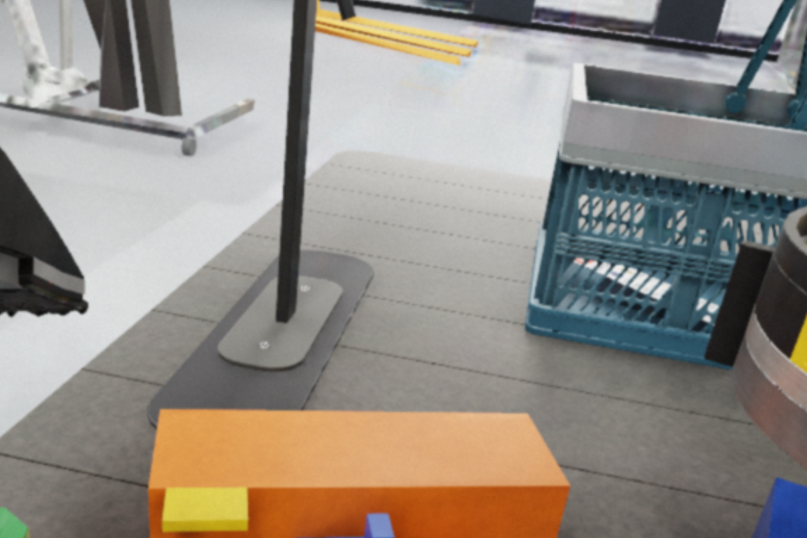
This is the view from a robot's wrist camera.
from the fingertips, is the surface at x=803, y=488 under 10 centimeters away
Answer yes or no.
Answer: no
distance gripper fingertips→the teal crate near x=740, y=126?
Answer: around 43.6 centimeters
Are the gripper fingertips closer than 30 centimeters to the orange block near x=345, y=495? Answer yes or no.
Answer: yes
